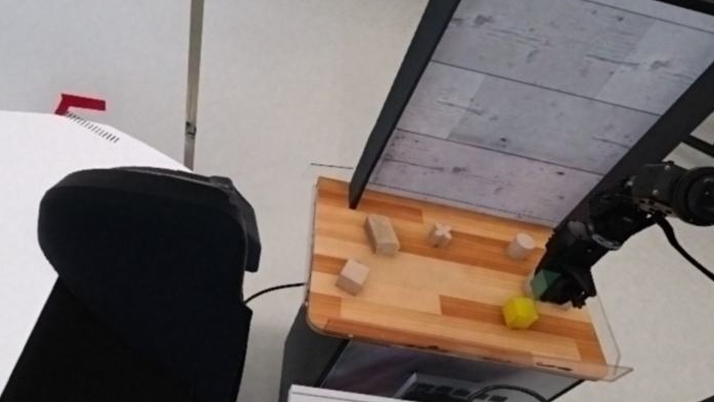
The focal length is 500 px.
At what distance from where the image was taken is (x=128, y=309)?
20.76 inches

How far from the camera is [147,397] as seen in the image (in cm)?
51.5

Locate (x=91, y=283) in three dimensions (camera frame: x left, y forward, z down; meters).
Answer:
(0.308, 0.542, 0.096)

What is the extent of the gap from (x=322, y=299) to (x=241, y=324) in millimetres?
130

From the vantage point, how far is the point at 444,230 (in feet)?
2.339

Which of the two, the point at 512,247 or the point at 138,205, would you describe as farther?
the point at 512,247

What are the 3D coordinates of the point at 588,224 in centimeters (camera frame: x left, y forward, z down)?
(-24.2, 55.5, 2.6)

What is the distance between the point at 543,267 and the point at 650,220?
13.1 centimetres

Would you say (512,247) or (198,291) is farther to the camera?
(512,247)

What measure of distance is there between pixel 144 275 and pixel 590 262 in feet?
1.585

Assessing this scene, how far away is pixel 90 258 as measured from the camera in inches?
21.03

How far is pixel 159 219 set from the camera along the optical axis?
500mm

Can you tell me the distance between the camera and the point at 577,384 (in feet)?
2.319

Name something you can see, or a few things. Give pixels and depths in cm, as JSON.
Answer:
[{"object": "rounded long wooden block", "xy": [376, 228], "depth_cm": 67.8}, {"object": "wooden cube", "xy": [353, 278], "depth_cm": 60.5}]

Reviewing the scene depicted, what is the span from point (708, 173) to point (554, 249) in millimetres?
171

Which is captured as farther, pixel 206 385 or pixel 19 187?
pixel 19 187

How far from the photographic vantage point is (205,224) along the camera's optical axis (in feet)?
1.588

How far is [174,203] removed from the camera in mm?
508
